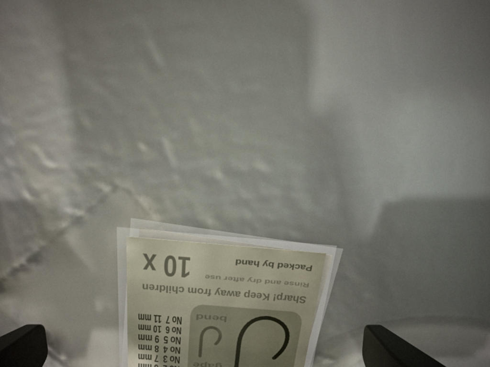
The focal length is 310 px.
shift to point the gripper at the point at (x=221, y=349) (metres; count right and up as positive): [0.00, -0.02]
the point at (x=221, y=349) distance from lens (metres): 0.11
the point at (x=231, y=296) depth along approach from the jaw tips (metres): 0.02
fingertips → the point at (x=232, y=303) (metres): 0.02
